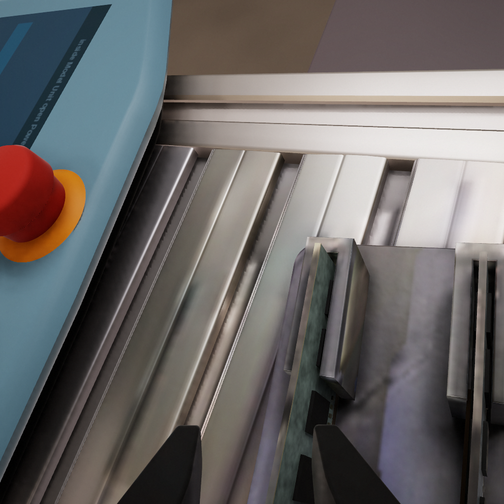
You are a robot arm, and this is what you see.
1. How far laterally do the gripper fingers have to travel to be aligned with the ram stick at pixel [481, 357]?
Right: 0.042 m
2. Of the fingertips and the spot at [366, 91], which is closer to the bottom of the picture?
The fingertips
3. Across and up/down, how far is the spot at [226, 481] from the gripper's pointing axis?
Left: 0.008 m; down: 0.044 m
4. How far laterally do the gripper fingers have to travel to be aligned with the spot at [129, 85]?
Left: 0.047 m
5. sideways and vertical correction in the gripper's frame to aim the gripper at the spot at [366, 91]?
Right: 0.041 m; up: 0.049 m
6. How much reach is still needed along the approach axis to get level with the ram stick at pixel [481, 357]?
0.008 m
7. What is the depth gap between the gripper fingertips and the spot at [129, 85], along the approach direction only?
0.128 m
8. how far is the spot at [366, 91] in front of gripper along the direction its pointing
0.123 m
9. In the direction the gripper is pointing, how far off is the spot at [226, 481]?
0.032 m
